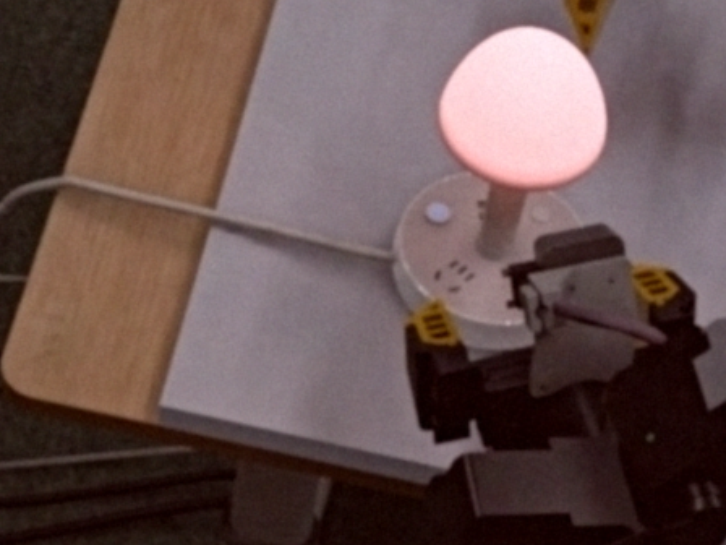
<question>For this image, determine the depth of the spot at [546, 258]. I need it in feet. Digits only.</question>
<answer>4.2</answer>
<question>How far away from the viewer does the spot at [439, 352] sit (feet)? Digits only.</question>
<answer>4.3</answer>
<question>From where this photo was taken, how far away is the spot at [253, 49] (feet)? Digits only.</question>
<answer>5.4</answer>
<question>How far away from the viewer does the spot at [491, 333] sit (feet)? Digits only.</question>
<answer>4.9</answer>
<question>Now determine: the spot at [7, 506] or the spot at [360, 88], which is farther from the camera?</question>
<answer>spot at [7, 506]</answer>
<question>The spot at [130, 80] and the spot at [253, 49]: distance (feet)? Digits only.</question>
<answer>0.3</answer>
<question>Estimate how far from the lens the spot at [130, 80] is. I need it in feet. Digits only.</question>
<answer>5.3</answer>
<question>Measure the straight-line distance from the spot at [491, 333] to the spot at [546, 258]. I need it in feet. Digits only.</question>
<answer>0.7</answer>
